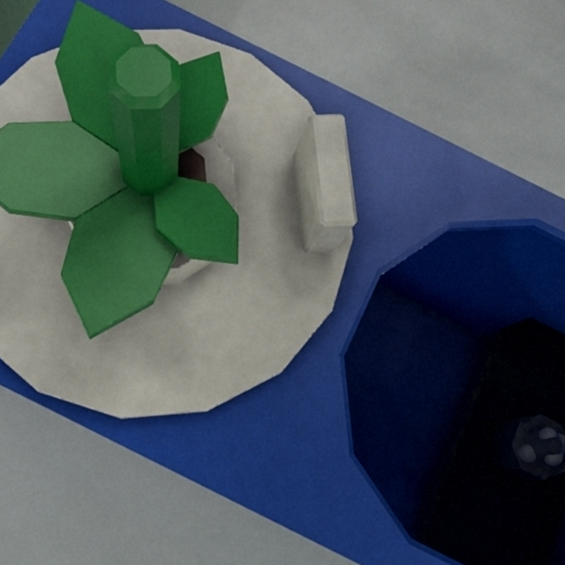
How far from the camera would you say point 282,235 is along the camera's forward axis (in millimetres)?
196

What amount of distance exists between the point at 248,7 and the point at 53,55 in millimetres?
185

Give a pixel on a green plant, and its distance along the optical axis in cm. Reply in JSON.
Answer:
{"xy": [149, 174], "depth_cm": 15.3}

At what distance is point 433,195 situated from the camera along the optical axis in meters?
0.209

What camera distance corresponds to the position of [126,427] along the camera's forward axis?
0.183m

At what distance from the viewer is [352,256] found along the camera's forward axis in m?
0.202

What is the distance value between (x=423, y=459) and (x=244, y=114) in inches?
7.09

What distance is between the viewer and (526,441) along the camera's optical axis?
0.293 metres

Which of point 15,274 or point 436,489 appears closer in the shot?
point 15,274

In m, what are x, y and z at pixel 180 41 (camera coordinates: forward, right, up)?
(0.205, -0.028, 0.066)

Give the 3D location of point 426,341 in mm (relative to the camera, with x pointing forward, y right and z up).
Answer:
(330, 63, -26)

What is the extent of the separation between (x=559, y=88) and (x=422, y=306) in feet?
0.454

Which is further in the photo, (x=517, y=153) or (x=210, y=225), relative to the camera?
(x=517, y=153)

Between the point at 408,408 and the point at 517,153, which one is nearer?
the point at 408,408

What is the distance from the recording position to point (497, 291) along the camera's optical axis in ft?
0.929

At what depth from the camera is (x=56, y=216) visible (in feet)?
0.517

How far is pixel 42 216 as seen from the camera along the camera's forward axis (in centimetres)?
15.7

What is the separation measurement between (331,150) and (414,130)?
0.046 m
